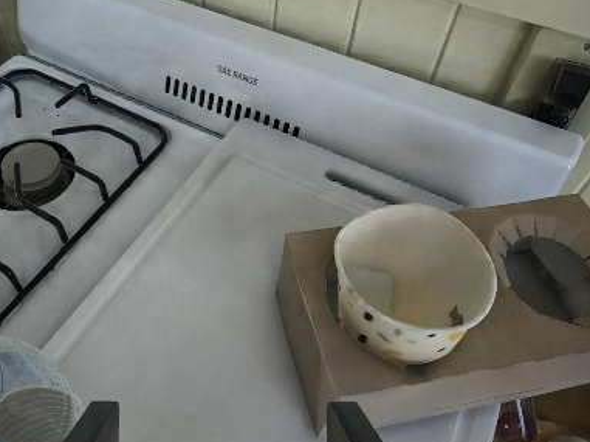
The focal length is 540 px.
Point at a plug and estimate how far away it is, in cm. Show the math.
Position in the image: (572, 98)
Edges: (553, 117), (582, 67)
Apparent span = √((582 − 553)² + (117 − 67)²) = 58 px
Actual span ≈ 4.6 cm
Distance from the camera = focal length × actual span / apparent span = 540 × 4.6 / 58 = 42.8 cm
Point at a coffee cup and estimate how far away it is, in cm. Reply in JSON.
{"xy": [443, 278], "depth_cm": 34.3}
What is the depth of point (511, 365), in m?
0.301
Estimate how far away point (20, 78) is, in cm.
66.2
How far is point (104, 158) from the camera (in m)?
0.597
